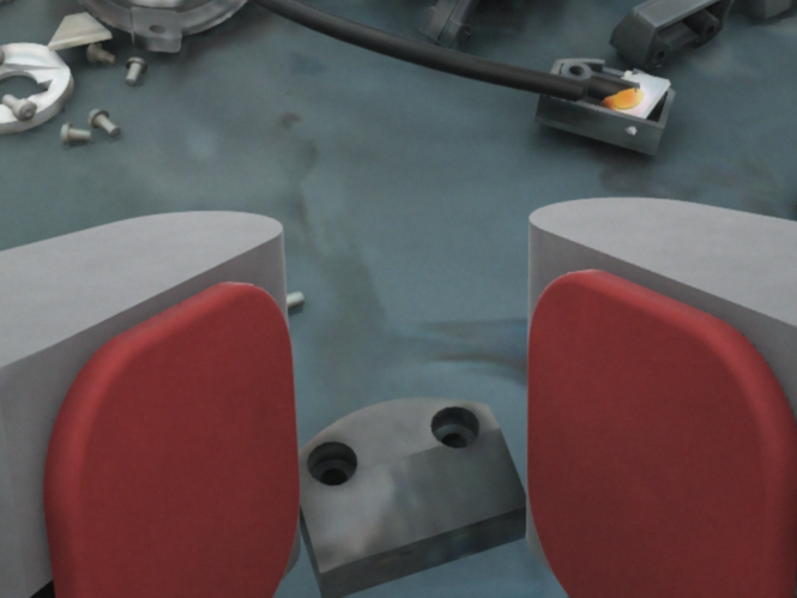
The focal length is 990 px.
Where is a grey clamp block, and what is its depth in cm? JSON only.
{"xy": [378, 494], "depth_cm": 10.3}
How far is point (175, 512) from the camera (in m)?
0.075
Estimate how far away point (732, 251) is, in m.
0.081
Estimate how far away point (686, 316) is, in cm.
7.0
